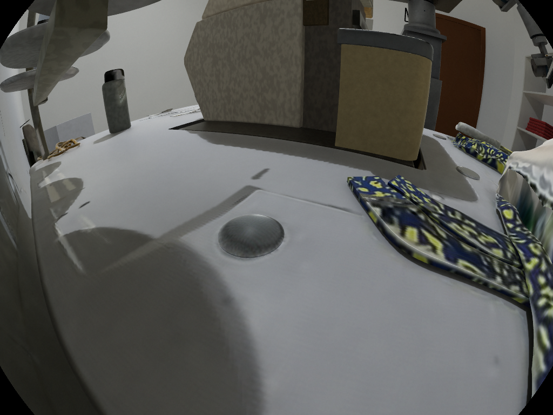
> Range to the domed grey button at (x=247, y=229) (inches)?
3.0 inches
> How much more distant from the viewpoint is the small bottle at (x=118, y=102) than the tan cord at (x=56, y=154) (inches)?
2.3 inches
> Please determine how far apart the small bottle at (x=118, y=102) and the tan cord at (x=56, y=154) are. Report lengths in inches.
5.6 inches
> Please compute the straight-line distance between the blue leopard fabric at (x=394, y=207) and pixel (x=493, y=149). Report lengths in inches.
9.4 inches
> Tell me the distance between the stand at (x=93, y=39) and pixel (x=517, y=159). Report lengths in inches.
10.6 inches
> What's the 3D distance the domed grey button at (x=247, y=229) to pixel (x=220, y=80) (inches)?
10.1 inches
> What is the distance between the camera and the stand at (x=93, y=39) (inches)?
2.4 inches
